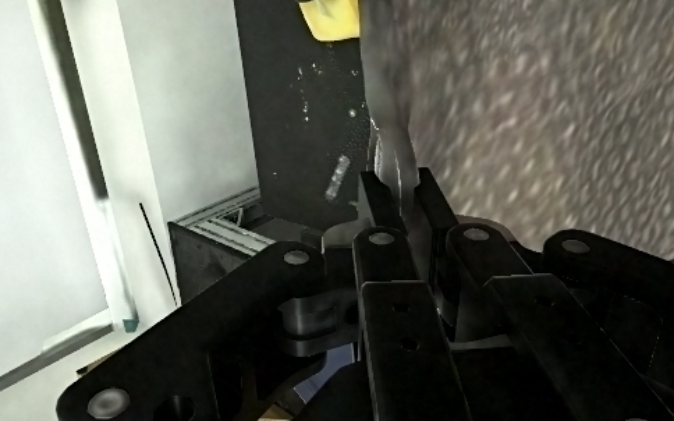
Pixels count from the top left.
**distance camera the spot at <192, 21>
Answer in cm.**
About 103.4 cm

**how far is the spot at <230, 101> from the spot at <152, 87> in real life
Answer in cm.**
About 17.5 cm

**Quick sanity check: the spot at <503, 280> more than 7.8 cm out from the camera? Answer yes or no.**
Yes

